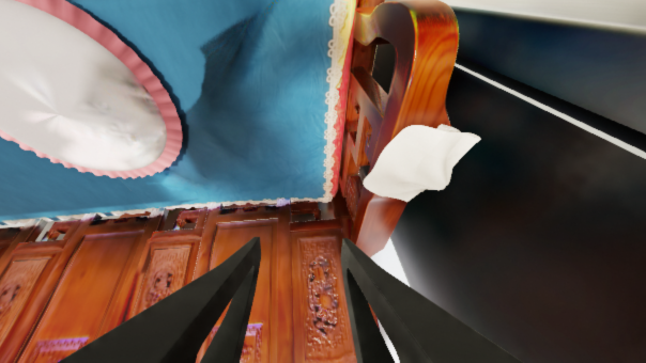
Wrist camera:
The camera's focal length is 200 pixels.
Distance from the claw tips to the white cloth at 400,163 is estimated at 19.9cm.
Measured at the fingertips, my distance to the brown wooden furniture at 424,82 is 20.8cm.
In the gripper's frame, the spot at pixel 643,88 sits relative to its pointing line, up or down, at 8.3cm up.
From the end effector fingertips to the spot at pixel 448,49 it is 22.8cm.
With respect to the fingers, the spot at pixel 498,239 is located on the right.
